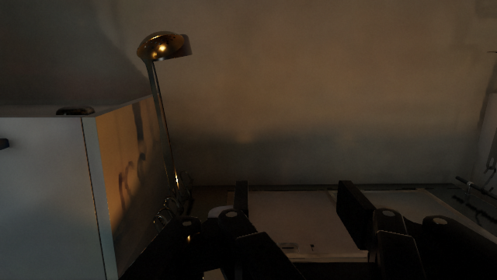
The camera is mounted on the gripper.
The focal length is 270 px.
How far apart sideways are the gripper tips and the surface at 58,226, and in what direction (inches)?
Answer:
12.7 inches left, roughly.
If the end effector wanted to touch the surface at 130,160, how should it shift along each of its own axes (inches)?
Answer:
The gripper should go 9.5 inches left, 3.6 inches down and 13.0 inches forward.
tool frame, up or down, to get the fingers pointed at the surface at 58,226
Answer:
To aim directly at the surface at 58,226, the end effector must shift, in its own frame, down.
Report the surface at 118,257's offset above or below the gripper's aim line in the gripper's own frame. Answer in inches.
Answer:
For the arm to point straight at the surface at 118,257, its up/down shift in the tool frame is 9.1 inches down.
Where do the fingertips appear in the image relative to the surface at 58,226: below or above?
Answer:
In the image, the fingertips are above the surface at 58,226.
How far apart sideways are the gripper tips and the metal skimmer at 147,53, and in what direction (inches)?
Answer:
7.3 inches left, roughly.
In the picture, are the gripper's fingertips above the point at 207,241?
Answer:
Yes.
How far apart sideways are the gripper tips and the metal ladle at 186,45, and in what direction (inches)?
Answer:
5.1 inches left, roughly.
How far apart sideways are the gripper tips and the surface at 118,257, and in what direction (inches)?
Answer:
9.5 inches left, roughly.
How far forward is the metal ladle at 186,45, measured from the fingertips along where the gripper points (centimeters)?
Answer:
Something like 35.2 centimeters.
